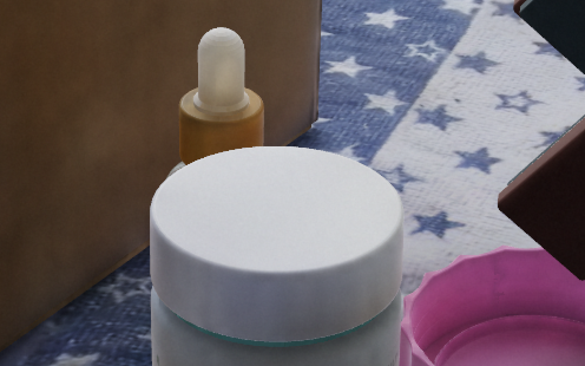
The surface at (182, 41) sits 624 mm from the camera.
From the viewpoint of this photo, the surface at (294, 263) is 448 mm away.
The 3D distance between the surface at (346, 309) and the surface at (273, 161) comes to 42 mm.
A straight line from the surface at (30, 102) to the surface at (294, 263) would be 146 mm long.
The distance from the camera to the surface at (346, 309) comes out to 453 mm.
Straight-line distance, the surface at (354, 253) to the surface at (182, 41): 185 mm.
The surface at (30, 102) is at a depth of 575 mm.
